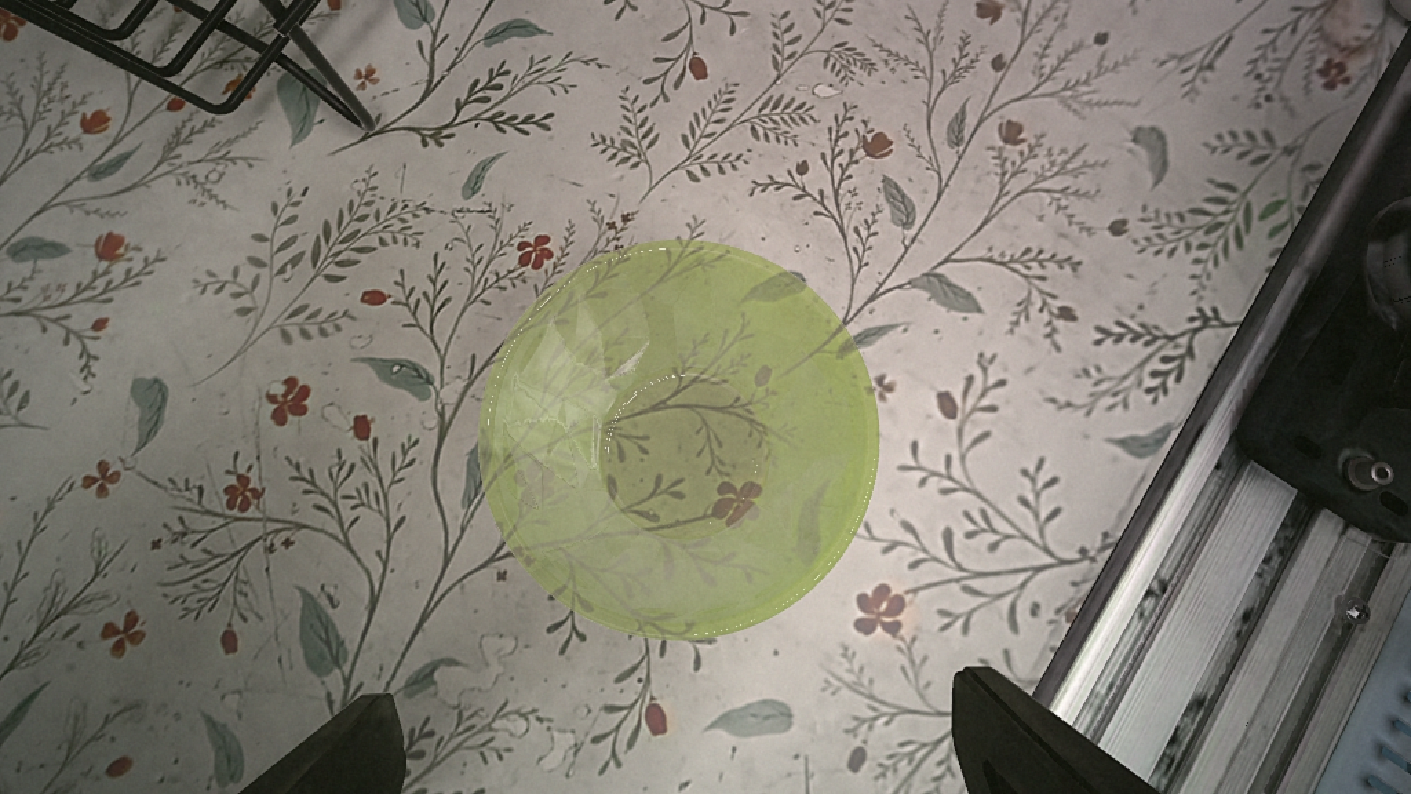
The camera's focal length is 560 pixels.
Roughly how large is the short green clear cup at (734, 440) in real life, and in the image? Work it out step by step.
Actual span ≈ 8.3 cm
Opposite edges: (478, 440), (880, 440)
Apparent span = 880 - 478 = 402 px
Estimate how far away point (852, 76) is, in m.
0.232
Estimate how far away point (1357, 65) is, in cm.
24.0
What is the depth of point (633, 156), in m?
0.224
